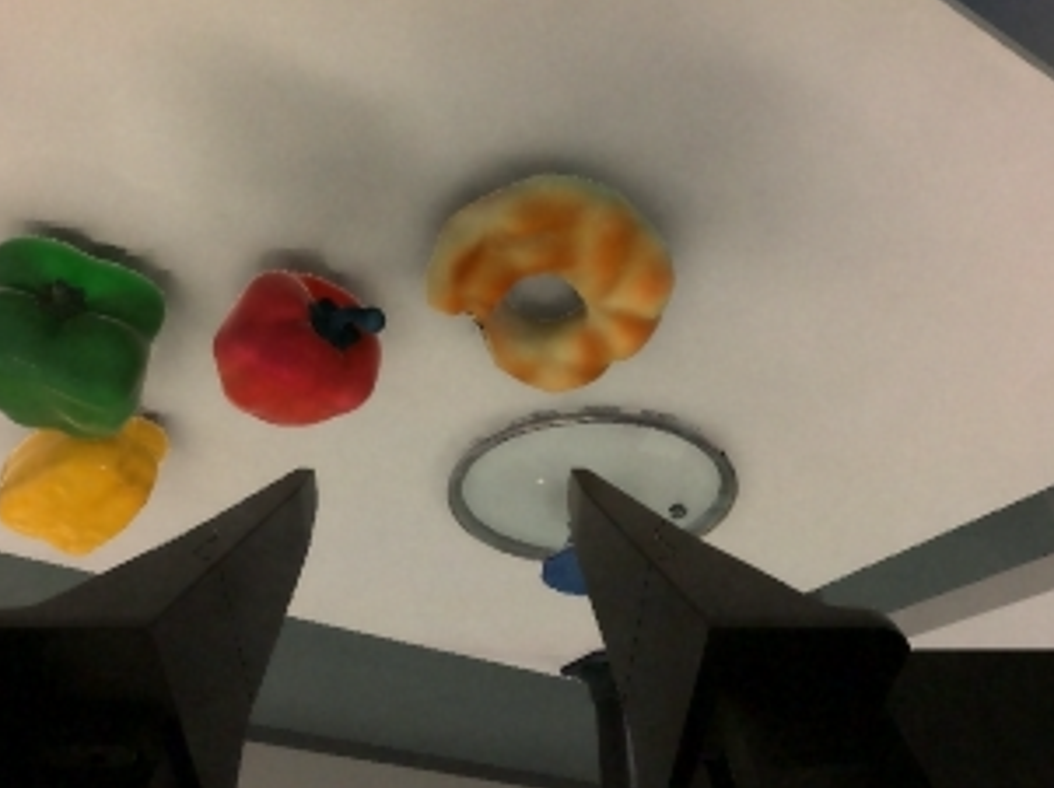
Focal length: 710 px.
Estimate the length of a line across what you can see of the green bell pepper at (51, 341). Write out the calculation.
Actual span: about 7.7 cm
Endpoints: (19, 423), (87, 254)
Span in pixels = sqrt((87 - 19)^2 + (423 - 254)^2) = 182 px
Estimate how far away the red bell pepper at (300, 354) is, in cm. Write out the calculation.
Actual span: about 6.6 cm
Endpoints: (224, 316), (374, 391)
Span in pixels = sqrt((374 - 224)^2 + (391 - 316)^2) = 168 px
Depth = focal length * actual span / span in pixels = 710 * 6.6 / 168 = 27.9 cm
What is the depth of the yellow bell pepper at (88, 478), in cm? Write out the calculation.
Actual span: about 8.0 cm
Endpoints: (15, 448), (146, 503)
Span in pixels = sqrt((146 - 15)^2 + (503 - 448)^2) = 142 px
Depth = focal length * actual span / span in pixels = 710 * 8.0 / 142 = 40.0 cm
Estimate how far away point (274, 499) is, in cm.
14.4
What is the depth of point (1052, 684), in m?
0.086
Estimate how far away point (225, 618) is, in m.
0.119
